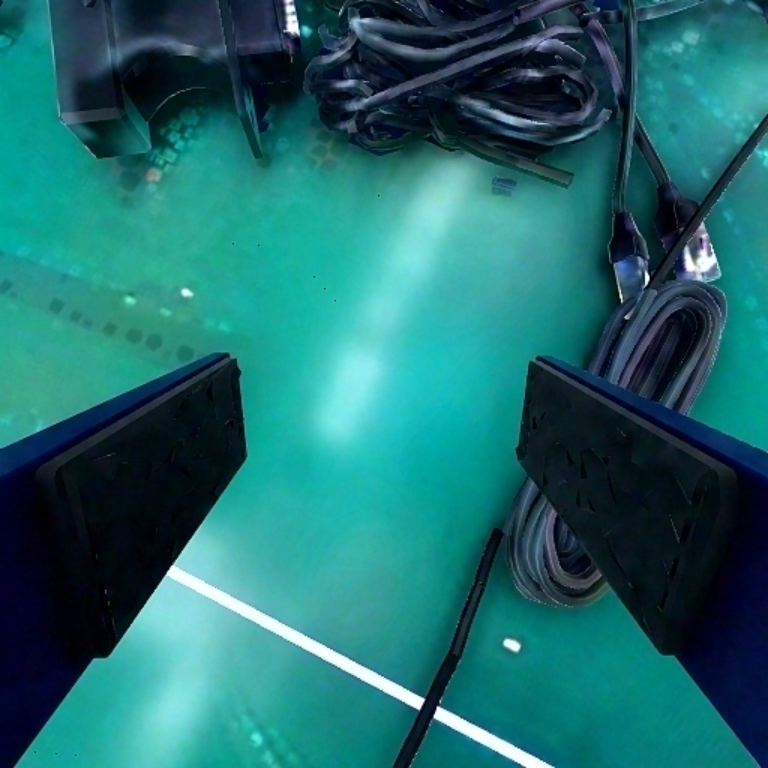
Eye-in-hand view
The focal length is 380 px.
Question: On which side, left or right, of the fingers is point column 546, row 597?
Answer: Right.

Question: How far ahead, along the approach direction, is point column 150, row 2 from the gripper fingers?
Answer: 7.5 cm.

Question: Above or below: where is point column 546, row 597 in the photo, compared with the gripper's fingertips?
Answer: Below.

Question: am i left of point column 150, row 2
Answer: No.

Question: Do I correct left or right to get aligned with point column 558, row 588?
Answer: Right.

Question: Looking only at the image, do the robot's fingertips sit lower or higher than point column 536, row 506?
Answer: Higher.

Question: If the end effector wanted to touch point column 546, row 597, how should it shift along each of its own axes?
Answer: 5.3 cm right, 6.9 cm down, 1.2 cm forward.

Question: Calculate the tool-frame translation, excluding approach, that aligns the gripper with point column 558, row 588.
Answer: 5.5 cm right, 6.4 cm down.

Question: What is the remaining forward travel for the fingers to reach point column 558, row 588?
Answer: 1.0 cm.

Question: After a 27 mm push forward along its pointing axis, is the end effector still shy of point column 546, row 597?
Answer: No.

